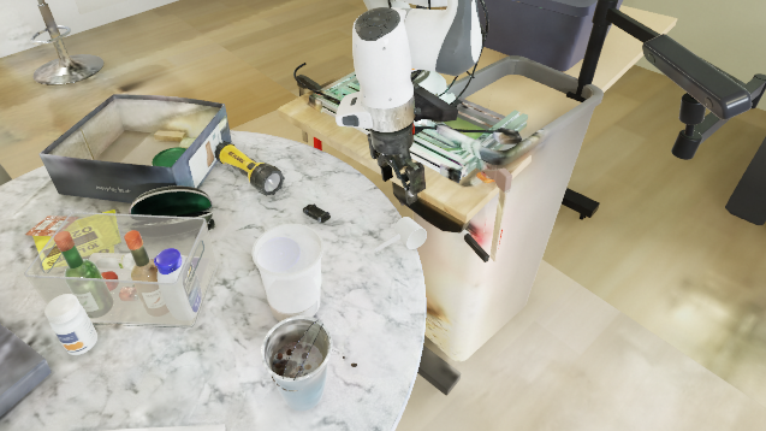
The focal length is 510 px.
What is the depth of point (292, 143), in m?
1.306
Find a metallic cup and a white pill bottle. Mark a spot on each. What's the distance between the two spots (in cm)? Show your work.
Metallic cup: at (314, 344), depth ≈ 70.5 cm
White pill bottle: at (83, 329), depth ≈ 81.4 cm
Difference in the image plane ≈ 38.3 cm
Depth difference = 81.4 − 70.5 = 10.9 cm
Distance = √(difference in the image plane² + depth difference²) = √(38.3² + 10.9²) = 39.8 cm
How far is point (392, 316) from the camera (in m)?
0.887
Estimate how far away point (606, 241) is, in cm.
199.9
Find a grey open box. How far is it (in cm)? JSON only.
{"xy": [76, 161], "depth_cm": 107.4}
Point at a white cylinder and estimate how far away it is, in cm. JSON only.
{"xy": [402, 229], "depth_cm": 100.5}
